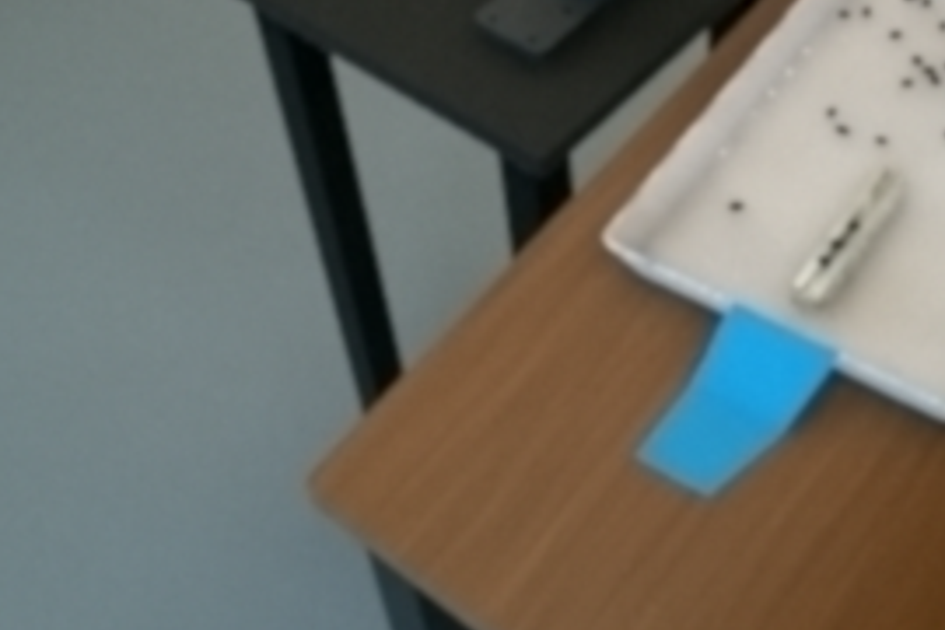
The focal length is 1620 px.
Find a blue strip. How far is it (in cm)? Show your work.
Pixel: (740, 425)
Edges: (689, 482), (787, 326)
Size in pixels = sqrt((787 - 689)**2 + (482 - 326)**2) = 184 px
Physical size ~ 11.1 cm
Distance from the camera = focal length * physical size / size in pixels = 1620 * 11.1 / 184 = 97.7 cm
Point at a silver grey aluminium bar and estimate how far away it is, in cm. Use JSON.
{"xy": [869, 197], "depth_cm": 108.2}
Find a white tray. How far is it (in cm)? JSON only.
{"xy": [915, 309], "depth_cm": 103.6}
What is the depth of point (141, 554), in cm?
176.0
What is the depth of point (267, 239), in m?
2.061
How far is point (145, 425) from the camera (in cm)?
187.5
